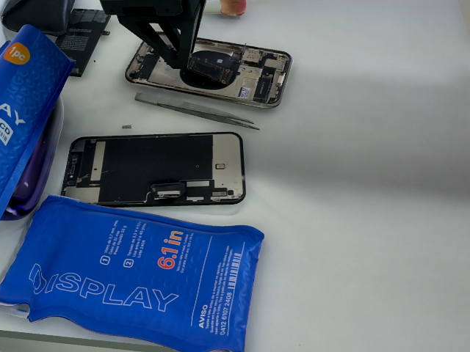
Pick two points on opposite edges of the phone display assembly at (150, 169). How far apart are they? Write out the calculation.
Real size ≈ 14.9 cm
Endpoints: (64, 172), (244, 167)
Size in pixels = √((244 − 64)² + (172 − 167)²) = 180 px
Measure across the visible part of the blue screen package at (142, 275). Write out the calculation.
Real size ≈ 16.7 cm
Endpoints: (17, 254), (251, 295)
Size in pixels = √((251 − 17)² + (295 − 254)²) = 238 px
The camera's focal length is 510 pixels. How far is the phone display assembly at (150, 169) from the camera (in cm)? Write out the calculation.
Distance from the camera = focal length × real size / size in pixels = 510 × 14.9 / 180 = 42.2 cm
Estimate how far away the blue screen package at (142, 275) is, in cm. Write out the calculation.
Distance from the camera = focal length × real size / size in pixels = 510 × 16.7 / 238 = 35.8 cm
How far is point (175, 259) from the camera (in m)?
0.352
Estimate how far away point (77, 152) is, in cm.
43.6
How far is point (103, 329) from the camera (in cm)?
33.4
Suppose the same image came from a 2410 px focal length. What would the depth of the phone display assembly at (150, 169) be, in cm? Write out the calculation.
Distance from the camera = focal length × real size / size in pixels = 2410 × 14.9 / 180 = 199.5 cm
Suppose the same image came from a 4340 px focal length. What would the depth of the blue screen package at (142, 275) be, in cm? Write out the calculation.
Distance from the camera = focal length × real size / size in pixels = 4340 × 16.7 / 238 = 304.5 cm
